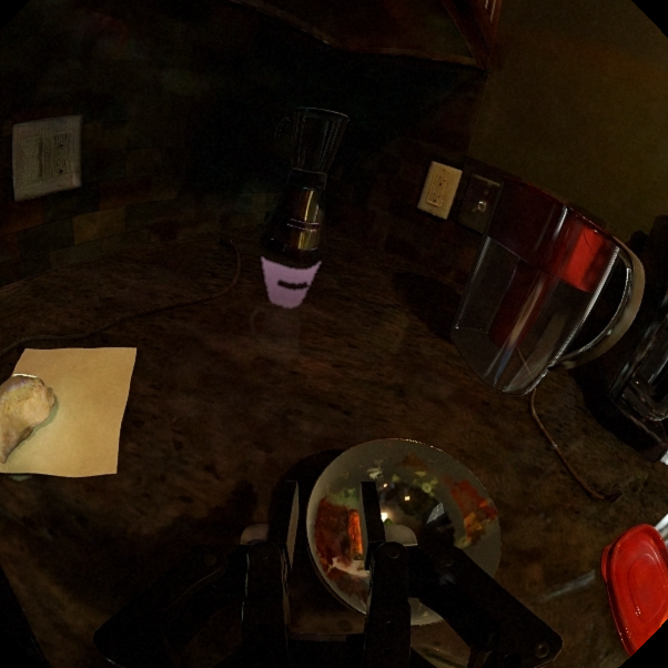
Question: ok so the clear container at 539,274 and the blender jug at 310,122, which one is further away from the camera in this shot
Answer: the blender jug

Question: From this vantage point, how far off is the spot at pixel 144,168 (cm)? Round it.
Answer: 41 cm

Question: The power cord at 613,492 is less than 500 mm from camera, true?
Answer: yes

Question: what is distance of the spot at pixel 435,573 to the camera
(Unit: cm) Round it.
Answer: 8 cm

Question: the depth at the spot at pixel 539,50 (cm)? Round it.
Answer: 33 cm

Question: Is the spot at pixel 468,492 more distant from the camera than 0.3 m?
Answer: no

